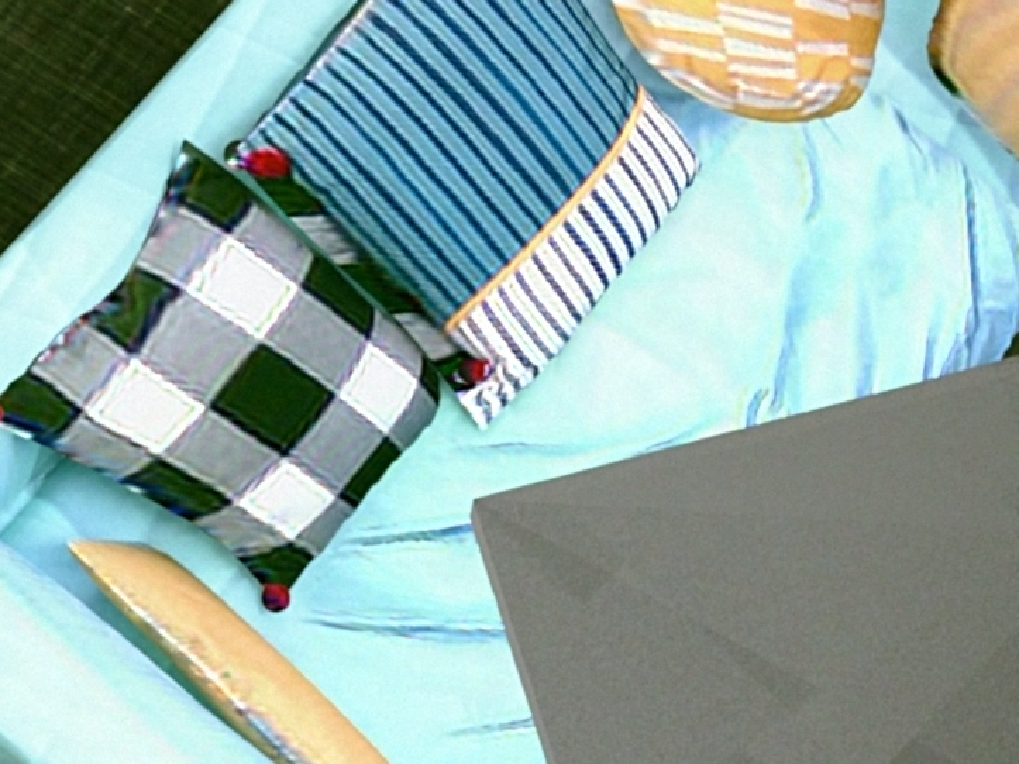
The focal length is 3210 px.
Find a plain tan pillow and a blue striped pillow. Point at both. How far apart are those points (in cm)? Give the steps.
Plain tan pillow: pixel (244, 657), depth ≈ 355.9 cm
Blue striped pillow: pixel (505, 231), depth ≈ 373.3 cm
Offset in the image plane ≈ 57.3 cm
Depth offset = 373.3 - 355.9 = 17.4 cm
Straight-line distance = sqrt(offset in the image plane^2 + depth offset^2) = sqrt(57.3^2 + 17.4^2) = 59.9 cm
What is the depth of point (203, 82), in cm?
372.3
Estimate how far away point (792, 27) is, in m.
3.823
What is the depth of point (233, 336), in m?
3.658
